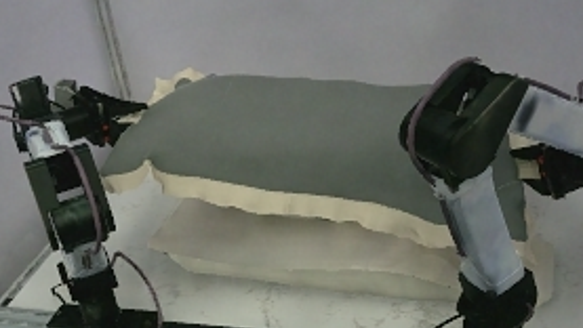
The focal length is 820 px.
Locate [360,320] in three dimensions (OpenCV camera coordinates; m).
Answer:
(0.107, 0.249, 1.329)

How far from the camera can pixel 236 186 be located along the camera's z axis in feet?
4.297

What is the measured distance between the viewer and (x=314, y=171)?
50.51 inches

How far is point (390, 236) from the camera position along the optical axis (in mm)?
1343

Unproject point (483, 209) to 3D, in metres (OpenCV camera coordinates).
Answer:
(0.221, 0.055, 1.028)

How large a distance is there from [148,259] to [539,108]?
0.814 meters

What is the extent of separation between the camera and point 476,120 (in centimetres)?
94.2

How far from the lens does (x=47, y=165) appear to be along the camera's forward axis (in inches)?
42.46

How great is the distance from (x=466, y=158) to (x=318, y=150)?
1.170 ft

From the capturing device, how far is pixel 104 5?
1931 millimetres

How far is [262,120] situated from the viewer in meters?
1.323

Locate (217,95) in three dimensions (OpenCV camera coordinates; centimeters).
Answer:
(-12.3, -11.3, 137.3)

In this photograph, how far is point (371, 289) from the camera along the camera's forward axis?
4.486 feet

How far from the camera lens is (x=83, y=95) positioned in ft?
4.650

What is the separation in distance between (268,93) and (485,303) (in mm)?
488
